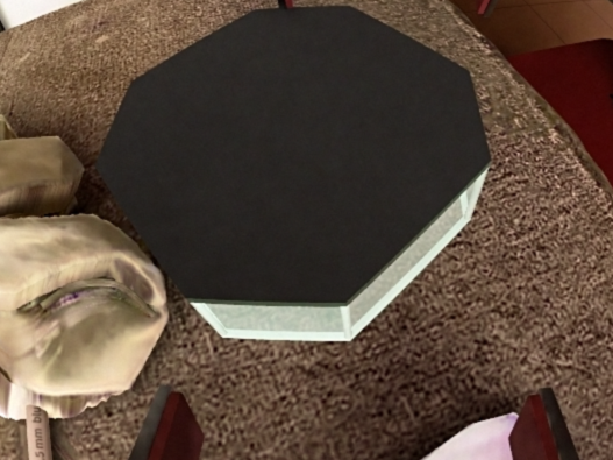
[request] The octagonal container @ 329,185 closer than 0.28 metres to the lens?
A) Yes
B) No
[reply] A
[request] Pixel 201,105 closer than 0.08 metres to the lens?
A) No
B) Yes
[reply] A
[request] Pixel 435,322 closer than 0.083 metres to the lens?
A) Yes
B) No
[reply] B
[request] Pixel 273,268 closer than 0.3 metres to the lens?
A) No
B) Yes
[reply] B
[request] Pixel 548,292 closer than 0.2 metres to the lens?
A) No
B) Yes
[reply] B
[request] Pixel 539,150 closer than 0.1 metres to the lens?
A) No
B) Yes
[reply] A
